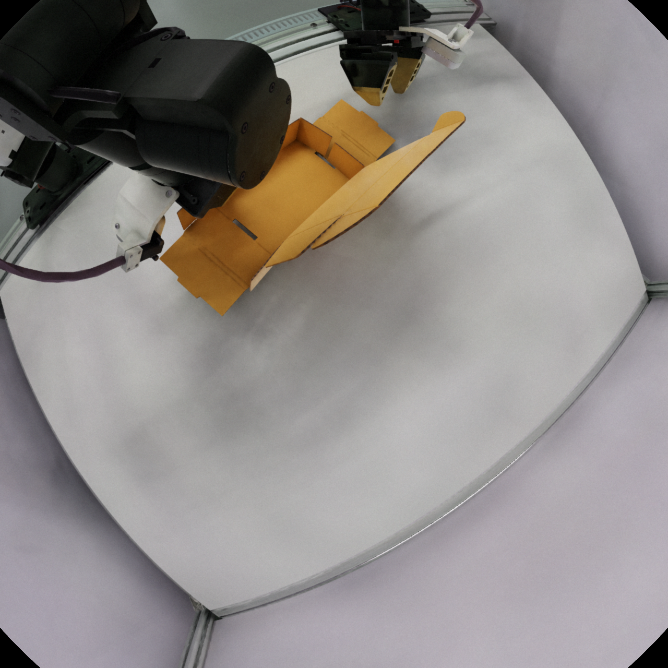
1. What is the depth value of the orange cardboard box at <291, 210>?
1: 0.537 m
2: 0.884 m
3: 0.326 m
4: 0.198 m
3
2. which one is more distant point <21, 315> or point <630, 443>
1: point <630, 443>
2: point <21, 315>
2
3. In this photo, does point <330, 362> lie less than 0.6 m from the point the shot was taken from?
1: No
2: Yes
2
4. how far point <226, 374> from the orange cardboard box at <291, 210>
1: 0.297 m
2: 0.209 m
2
5. Say the depth of point <467, 301>.
1: 0.683 m
2: 0.207 m
3: 0.114 m
4: 0.376 m
4
